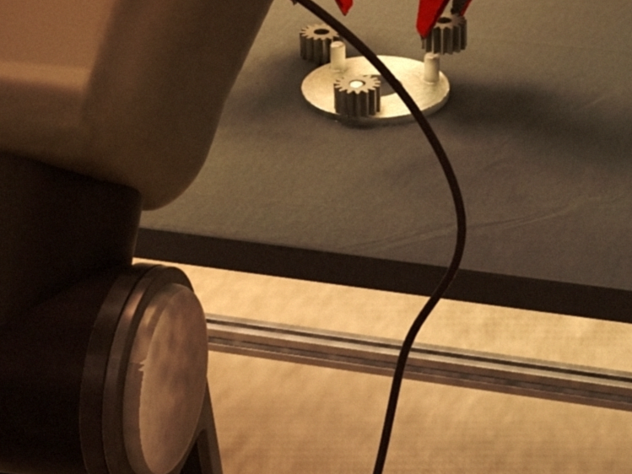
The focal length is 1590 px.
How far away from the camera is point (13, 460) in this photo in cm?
84.3

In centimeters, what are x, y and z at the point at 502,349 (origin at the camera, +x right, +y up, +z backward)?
(31.7, -19.2, -269.6)

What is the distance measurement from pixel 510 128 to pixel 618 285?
27.4 cm

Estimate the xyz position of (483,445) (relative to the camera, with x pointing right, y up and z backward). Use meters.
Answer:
(0.261, -0.325, -2.468)

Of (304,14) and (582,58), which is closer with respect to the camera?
(582,58)

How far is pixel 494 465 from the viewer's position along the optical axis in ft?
7.959

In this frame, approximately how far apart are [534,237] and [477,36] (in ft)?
1.327

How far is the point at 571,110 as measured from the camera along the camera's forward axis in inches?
56.69

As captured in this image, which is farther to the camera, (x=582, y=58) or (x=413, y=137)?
(x=582, y=58)

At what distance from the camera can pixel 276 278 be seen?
2919mm

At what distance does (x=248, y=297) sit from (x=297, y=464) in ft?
1.621

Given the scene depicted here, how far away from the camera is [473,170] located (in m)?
1.344

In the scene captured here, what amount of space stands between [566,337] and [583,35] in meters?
1.201

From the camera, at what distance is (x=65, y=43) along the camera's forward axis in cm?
80.3

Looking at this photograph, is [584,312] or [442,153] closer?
[442,153]

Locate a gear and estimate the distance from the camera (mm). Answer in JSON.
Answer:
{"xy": [454, 35], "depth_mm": 1443}

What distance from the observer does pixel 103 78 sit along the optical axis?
0.798m

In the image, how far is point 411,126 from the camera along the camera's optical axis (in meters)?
1.422
